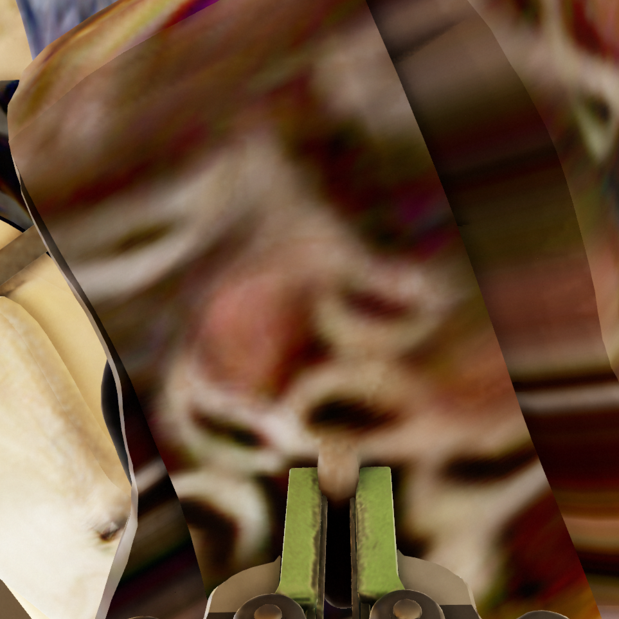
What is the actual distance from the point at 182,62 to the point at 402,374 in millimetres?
86

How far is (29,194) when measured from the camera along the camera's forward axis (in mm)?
181

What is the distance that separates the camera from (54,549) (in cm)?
51.0

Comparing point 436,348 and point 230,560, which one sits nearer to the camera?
point 436,348

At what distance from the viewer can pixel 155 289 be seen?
0.186 metres

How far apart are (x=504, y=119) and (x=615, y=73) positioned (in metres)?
0.041

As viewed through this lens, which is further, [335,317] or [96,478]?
[96,478]

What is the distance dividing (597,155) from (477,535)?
0.099 metres

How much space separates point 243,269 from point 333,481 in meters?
0.057

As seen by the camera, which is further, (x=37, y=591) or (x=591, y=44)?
(x=37, y=591)

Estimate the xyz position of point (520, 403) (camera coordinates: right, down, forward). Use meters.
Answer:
(0.061, 0.027, 0.208)

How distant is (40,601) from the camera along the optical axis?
52.5 cm

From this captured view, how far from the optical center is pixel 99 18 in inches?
6.94

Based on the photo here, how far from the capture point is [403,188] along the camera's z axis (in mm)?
153

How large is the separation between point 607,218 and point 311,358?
86 mm

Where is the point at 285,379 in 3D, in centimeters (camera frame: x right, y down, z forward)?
(-0.6, 1.6, 16.3)

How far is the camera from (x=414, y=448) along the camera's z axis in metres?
0.161

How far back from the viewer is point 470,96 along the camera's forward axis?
17.2 cm

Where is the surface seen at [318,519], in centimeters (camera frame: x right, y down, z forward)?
(0.2, 4.0, 13.9)

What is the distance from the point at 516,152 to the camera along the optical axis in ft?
0.568

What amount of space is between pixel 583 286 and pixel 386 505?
0.257ft

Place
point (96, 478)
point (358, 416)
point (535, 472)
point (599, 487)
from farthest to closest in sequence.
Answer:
1. point (96, 478)
2. point (599, 487)
3. point (535, 472)
4. point (358, 416)

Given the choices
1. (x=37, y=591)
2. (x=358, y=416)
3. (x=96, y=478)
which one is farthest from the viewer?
(x=37, y=591)
